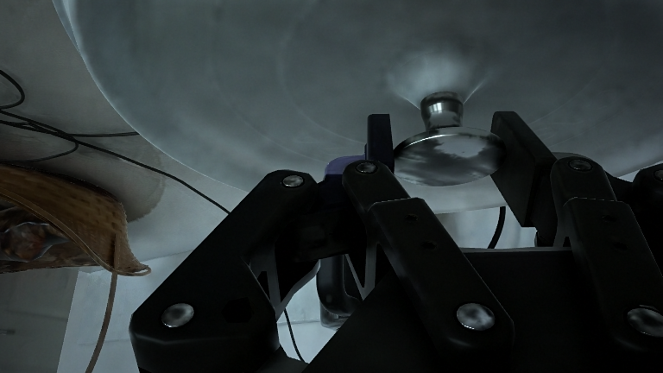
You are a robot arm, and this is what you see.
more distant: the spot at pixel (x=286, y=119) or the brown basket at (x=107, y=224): the brown basket at (x=107, y=224)
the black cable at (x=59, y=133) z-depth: 542 mm
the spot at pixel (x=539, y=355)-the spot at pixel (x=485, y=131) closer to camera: the spot at pixel (x=539, y=355)
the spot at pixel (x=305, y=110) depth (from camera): 191 mm
